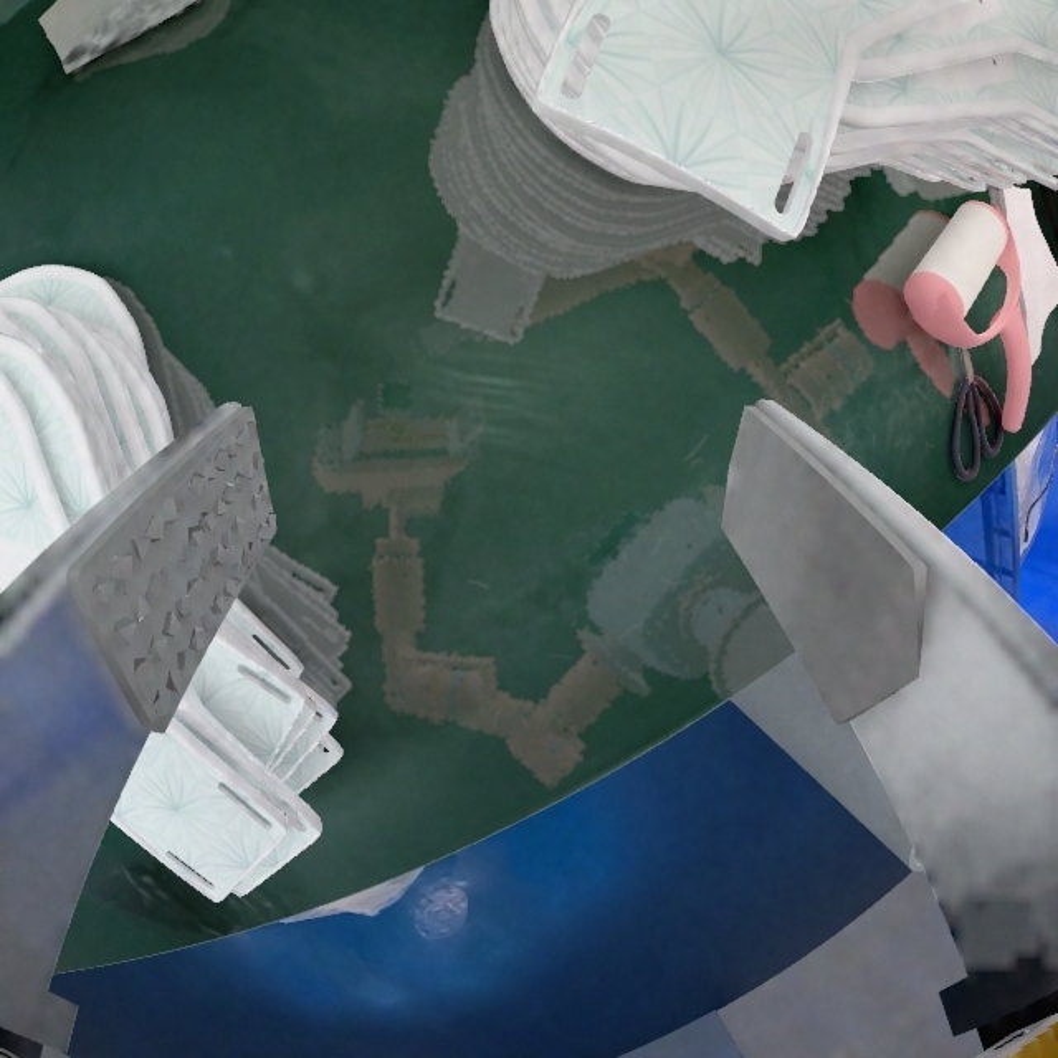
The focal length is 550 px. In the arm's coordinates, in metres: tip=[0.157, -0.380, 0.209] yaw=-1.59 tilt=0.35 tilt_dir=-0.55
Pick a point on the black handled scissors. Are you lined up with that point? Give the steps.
Black handled scissors: pixel (969, 384)
Spot straight below the gripper: (435, 422)
Error right in the image ~ 0.384 m
Error up in the image ~ 0.044 m
Image right, in the arm's axes = (cos(yaw), sin(yaw)) = (cos(-1.59), sin(-1.59)) = (-0.019, -1.000)
Image up, in the arm's axes = (-sin(yaw), cos(yaw)) = (1.000, -0.019)
Move = error right * image right + error up * image up = 0.384 * (-0.019, -1.000) + 0.044 * (1.000, -0.019) = (0.037, -0.385) m
New position = tip + move = (0.157, -0.380) + (0.037, -0.385) = (0.194, -0.765) m
Length of the move = sqrt(0.037**2 + (-0.385)**2) = 0.387 m
Lined up (within 0.02 m)? 0.387 >= 0.02, so no
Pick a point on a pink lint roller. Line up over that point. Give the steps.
Pink lint roller: pixel (951, 278)
Spot straight below the gripper: (435, 422)
Error right in the image ~ 0.301 m
Error up in the image ~ 0.105 m
Image right, in the arm's axes = (cos(yaw), sin(yaw)) = (cos(-1.59), sin(-1.59)) = (-0.019, -1.000)
Image up, in the arm's axes = (-sin(yaw), cos(yaw)) = (1.000, -0.019)
Move = error right * image right + error up * image up = 0.301 * (-0.019, -1.000) + 0.105 * (1.000, -0.019) = (0.099, -0.303) m
New position = tip + move = (0.157, -0.380) + (0.099, -0.303) = (0.256, -0.683) m
Length of the move = sqrt(0.099**2 + (-0.303)**2) = 0.319 m
Lined up before moving (within 0.02 m)? 0.319 >= 0.02, so no
